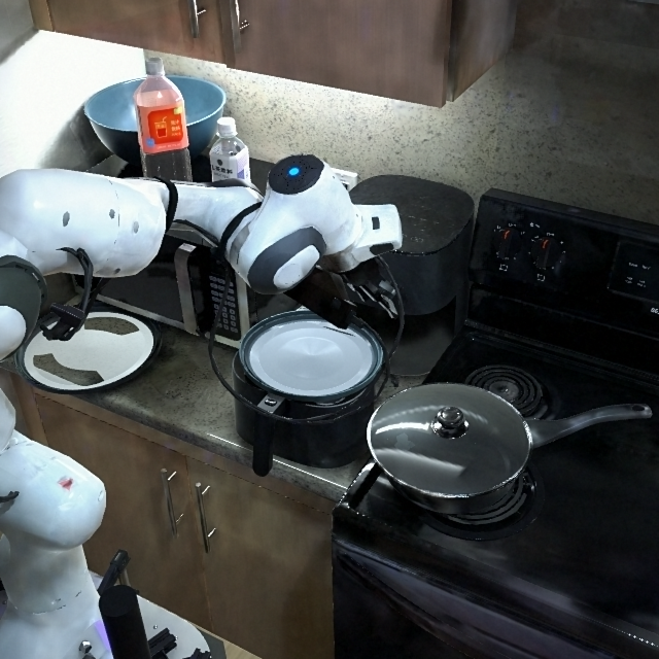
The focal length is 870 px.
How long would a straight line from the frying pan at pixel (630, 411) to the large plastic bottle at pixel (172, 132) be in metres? 0.93 m
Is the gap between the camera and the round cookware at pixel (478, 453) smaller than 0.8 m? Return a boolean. False
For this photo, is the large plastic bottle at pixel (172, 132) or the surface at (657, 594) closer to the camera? The surface at (657, 594)
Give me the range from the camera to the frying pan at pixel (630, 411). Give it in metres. 1.42 m
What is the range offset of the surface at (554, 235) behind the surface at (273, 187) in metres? 0.51 m
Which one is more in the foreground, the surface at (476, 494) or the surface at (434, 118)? The surface at (476, 494)
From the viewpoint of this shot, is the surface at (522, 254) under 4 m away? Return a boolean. True
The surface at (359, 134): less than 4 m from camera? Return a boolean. True
